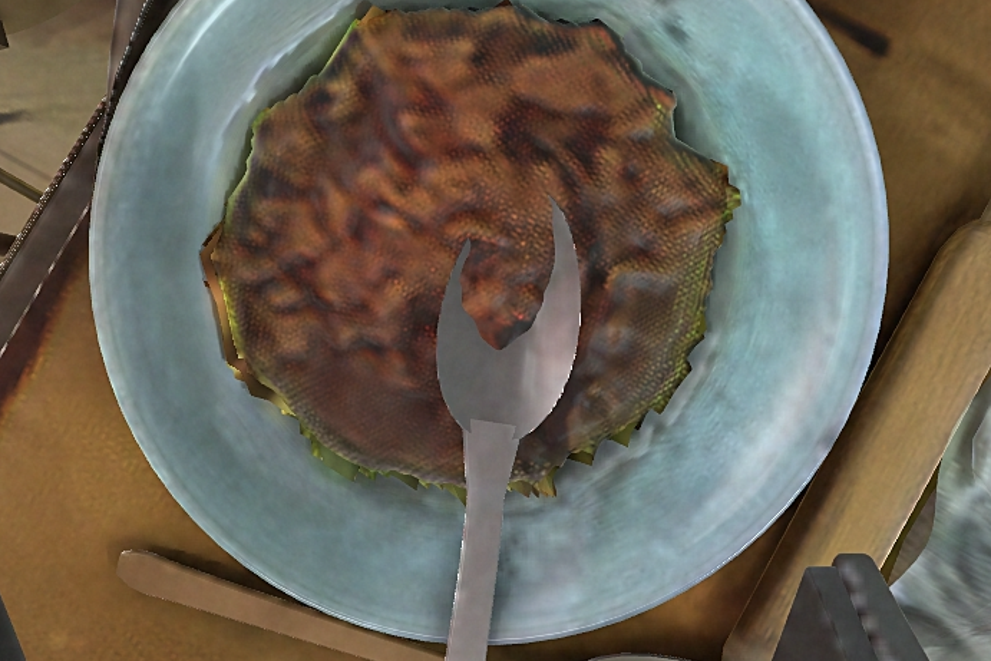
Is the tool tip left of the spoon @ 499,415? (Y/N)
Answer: Y
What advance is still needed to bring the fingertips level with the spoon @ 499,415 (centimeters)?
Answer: 10.9 centimeters along the approach axis.
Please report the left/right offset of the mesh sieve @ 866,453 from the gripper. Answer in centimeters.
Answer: 12.8 centimeters to the right, more or less.
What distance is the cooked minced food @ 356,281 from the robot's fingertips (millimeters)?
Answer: I'd put it at 136 millimeters.
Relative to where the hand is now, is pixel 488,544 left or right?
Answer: Right, no doubt.
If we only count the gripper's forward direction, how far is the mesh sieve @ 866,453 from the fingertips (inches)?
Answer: The mesh sieve @ 866,453: 4.8 inches.
